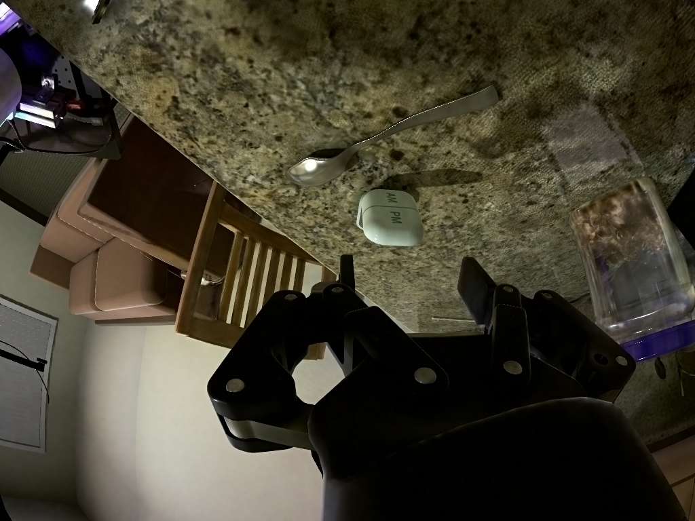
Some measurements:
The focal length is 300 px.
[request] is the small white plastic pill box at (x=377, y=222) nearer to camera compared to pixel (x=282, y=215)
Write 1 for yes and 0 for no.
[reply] 1
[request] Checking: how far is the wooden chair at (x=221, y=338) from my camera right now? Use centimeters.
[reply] The range from the camera to the wooden chair at (x=221, y=338) is 70.3 centimeters.
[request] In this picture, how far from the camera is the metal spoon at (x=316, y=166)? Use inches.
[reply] Along the camera's viewing axis, the metal spoon at (x=316, y=166) is 8.4 inches out.
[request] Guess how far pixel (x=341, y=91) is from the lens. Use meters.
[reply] The distance between the lens and pixel (x=341, y=91) is 0.166 meters.
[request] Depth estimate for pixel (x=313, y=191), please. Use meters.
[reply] Measured from the camera, pixel (x=313, y=191) is 0.261 meters away.
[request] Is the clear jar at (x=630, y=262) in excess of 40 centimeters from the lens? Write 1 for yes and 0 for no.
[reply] 0
